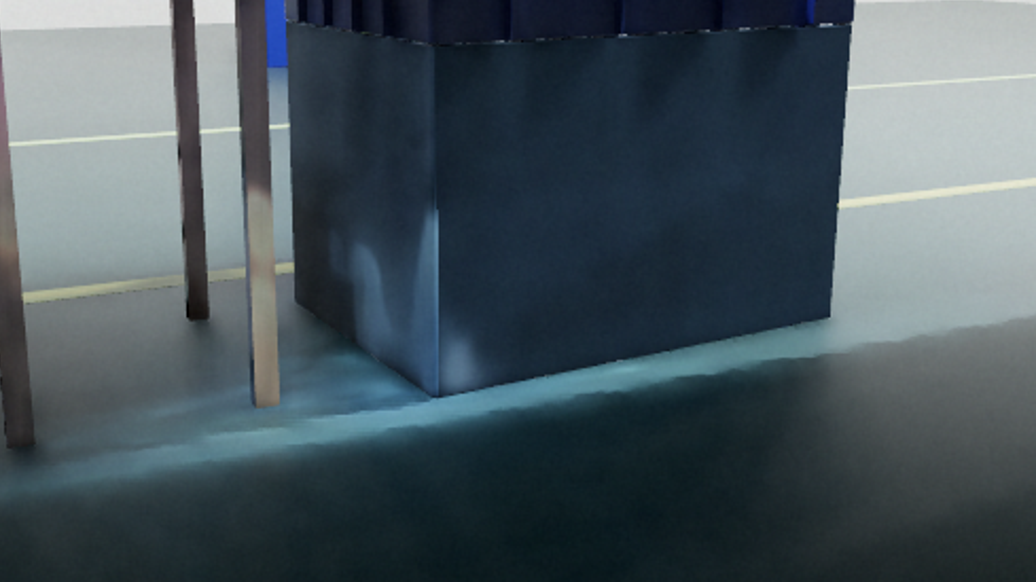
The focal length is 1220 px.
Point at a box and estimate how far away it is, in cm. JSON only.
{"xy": [581, 189], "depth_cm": 124.8}
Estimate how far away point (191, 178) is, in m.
1.423
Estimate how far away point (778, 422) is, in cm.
116.0
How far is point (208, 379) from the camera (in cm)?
127.0
